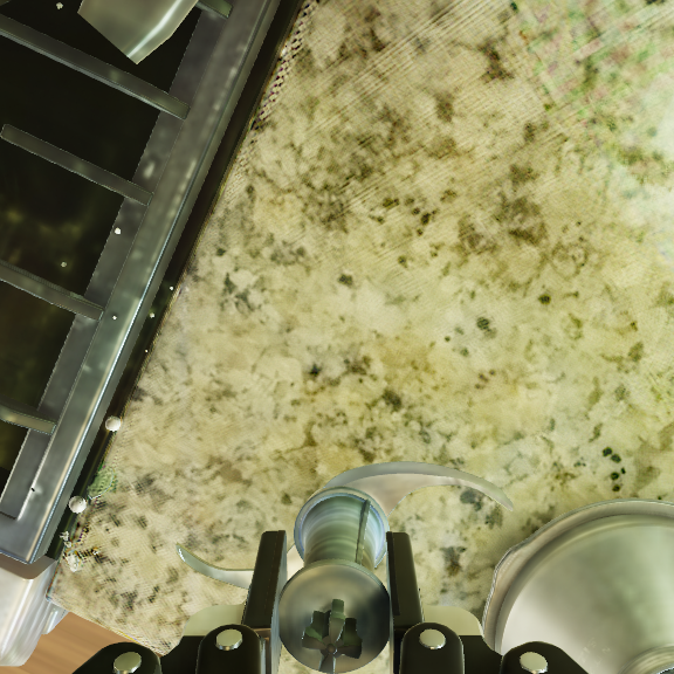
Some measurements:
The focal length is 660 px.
**Is the gripper going to be short of the stove grate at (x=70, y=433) even after moving 190 millimetres in the direction it points? Answer yes or no.**
No.

**To grab the stove grate, do I steer left or right? Reply in plain English.**
Confirmed: left.

